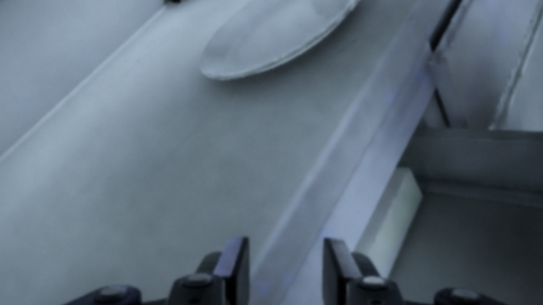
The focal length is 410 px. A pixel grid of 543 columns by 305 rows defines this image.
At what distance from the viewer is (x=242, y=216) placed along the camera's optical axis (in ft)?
0.838

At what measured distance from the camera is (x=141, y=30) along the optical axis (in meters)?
0.771

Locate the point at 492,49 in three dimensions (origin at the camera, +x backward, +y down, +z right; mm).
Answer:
(-460, -117, 250)

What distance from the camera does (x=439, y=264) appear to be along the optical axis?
1.242 ft

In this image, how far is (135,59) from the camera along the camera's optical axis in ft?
2.140

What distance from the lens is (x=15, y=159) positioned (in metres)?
0.604

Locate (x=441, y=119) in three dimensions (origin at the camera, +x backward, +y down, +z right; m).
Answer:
(-0.444, -0.036, 0.186)

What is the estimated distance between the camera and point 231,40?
18.07 inches

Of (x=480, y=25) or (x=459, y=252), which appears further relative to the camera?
(x=480, y=25)

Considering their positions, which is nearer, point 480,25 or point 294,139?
point 294,139

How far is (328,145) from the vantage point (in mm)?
262

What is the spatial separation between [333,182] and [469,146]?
19.1cm

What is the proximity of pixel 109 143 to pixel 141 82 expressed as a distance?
0.422 ft

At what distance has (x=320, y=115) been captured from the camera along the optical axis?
288 mm

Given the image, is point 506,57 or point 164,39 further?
point 164,39

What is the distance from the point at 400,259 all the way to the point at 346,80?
7.92 inches

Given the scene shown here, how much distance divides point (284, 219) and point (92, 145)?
12.90 inches
